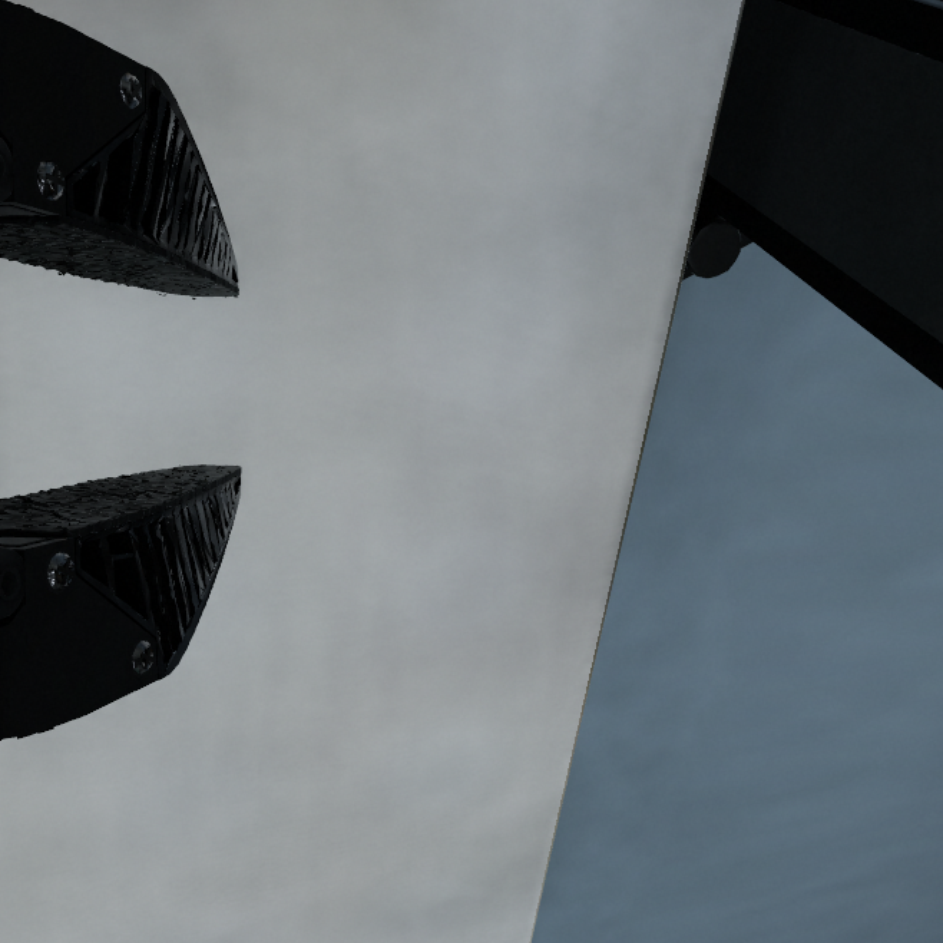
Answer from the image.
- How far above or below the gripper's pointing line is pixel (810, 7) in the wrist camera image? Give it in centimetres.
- up by 19.3 centimetres
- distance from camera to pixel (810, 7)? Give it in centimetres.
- 51.8 centimetres
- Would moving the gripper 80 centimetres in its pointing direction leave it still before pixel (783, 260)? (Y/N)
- N
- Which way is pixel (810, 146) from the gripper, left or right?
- right
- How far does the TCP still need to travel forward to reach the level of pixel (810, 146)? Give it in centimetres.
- 35.5 centimetres
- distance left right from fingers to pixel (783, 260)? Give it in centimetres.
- right by 14.2 centimetres
